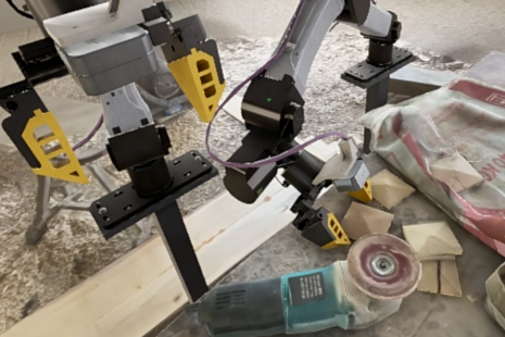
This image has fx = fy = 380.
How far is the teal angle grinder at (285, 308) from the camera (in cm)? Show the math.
Physical span ≈ 25.9 cm
Opposite edges: (210, 334), (420, 262)
Apparent span = sqrt((420 - 210)^2 + (334 - 262)^2) = 222 px
Distance = focal length * physical span / apparent span = 380 * 25.9 / 222 = 44.3 cm
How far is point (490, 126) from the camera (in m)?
0.773
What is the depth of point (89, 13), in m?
0.215
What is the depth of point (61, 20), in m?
0.210
